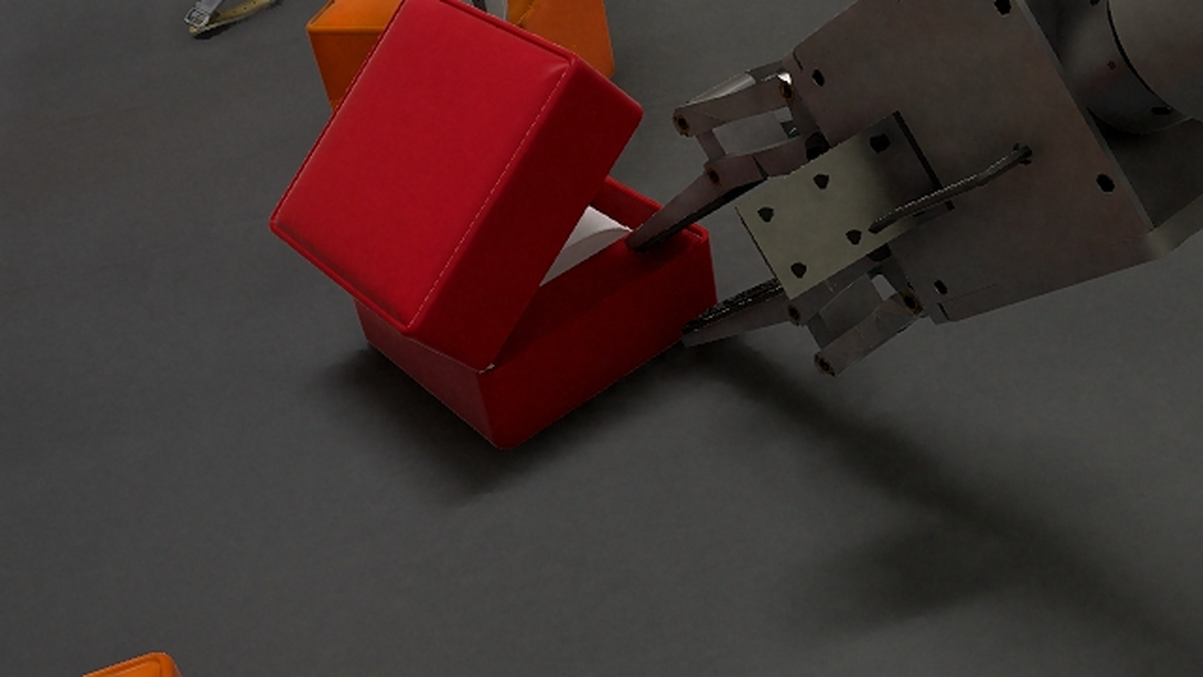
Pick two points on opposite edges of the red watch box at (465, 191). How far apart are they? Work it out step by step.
True size: about 14.2 cm
Edge pixels: (346, 93), (659, 351)
Apparent size = sqrt((659 - 346)^2 + (351 - 93)^2) = 406 px
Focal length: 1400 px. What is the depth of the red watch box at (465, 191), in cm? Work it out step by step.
Distance = focal length * true size / apparent size = 1400 * 14.2 / 406 = 49.0 cm
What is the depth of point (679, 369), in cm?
50.4
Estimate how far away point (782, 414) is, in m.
0.477
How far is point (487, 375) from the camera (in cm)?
46.1
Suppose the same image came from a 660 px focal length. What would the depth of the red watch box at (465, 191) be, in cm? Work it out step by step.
Distance = focal length * true size / apparent size = 660 * 14.2 / 406 = 23.1 cm
